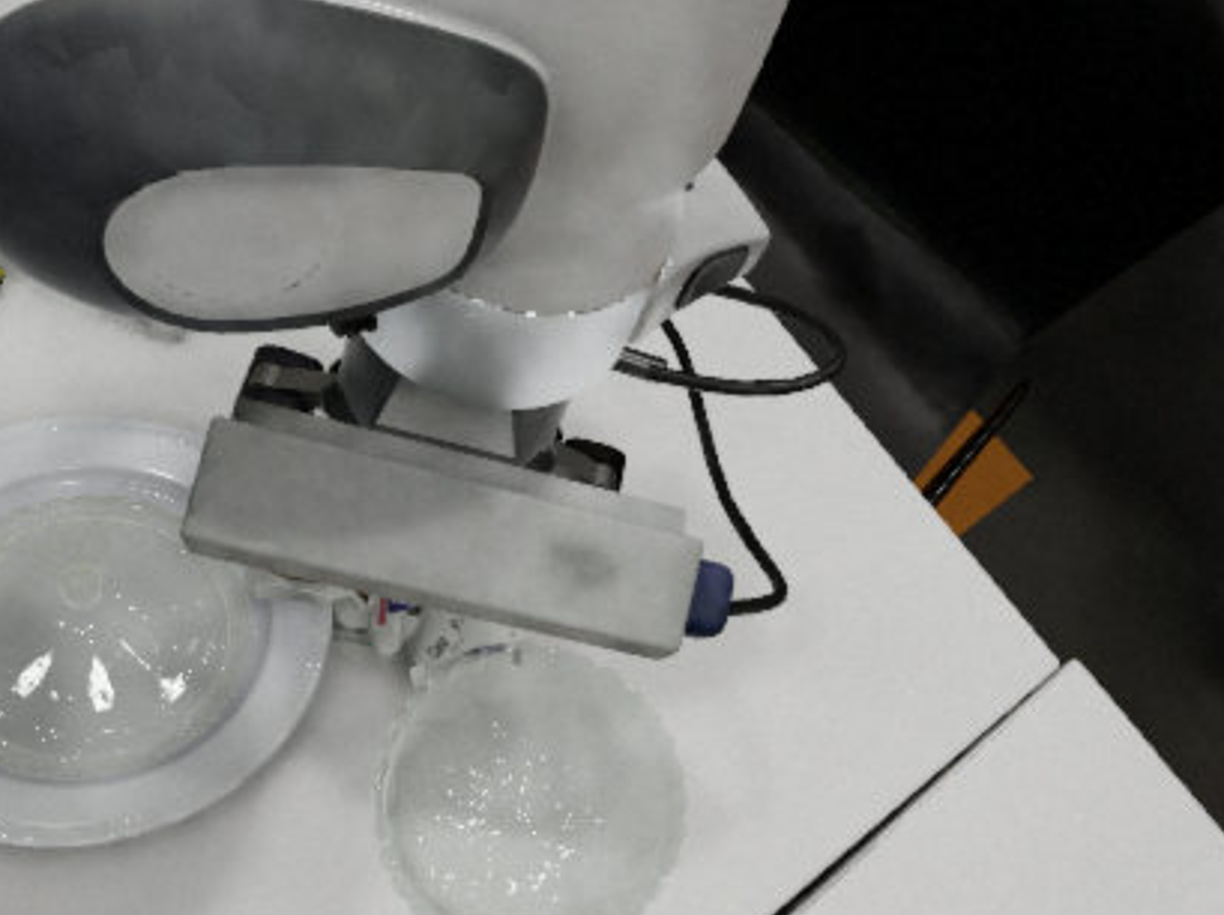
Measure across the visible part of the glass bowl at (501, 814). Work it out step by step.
True size ≈ 12.5 cm
Edges: (371, 802), (688, 802)
Size in the image = 688 − 371 = 317 px
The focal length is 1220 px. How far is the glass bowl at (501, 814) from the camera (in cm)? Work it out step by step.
Distance = focal length × true size ÷ size in the image = 1220 × 12.5 ÷ 317 = 48.1 cm
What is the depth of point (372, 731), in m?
0.52
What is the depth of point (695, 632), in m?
0.35
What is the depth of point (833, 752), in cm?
59.1
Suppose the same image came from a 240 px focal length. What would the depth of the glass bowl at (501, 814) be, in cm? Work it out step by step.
Distance = focal length × true size ÷ size in the image = 240 × 12.5 ÷ 317 = 9.5 cm
